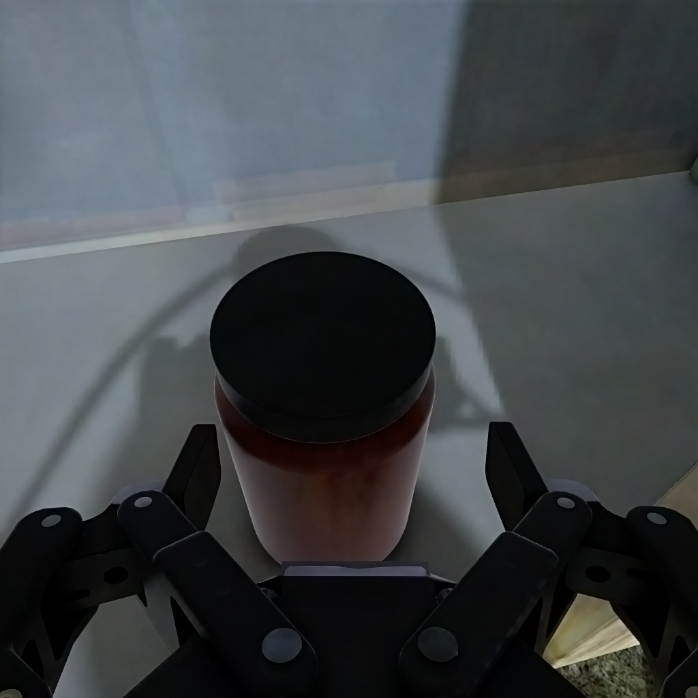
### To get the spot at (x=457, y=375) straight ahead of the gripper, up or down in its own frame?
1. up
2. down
2. down

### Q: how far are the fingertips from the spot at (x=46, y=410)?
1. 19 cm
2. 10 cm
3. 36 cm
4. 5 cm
1. 19 cm

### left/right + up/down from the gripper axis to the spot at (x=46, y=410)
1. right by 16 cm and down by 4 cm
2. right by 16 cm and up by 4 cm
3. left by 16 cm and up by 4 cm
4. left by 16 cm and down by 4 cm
4. left by 16 cm and down by 4 cm

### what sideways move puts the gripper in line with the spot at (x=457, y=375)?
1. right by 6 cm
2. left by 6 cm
1. right by 6 cm

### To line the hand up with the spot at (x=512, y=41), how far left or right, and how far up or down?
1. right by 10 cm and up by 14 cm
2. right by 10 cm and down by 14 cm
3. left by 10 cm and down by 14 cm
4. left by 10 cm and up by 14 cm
1. right by 10 cm and up by 14 cm

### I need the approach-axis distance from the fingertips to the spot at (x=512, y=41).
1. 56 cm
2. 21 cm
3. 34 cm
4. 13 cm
2. 21 cm

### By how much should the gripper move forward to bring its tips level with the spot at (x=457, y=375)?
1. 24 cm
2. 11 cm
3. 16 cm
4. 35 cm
2. 11 cm

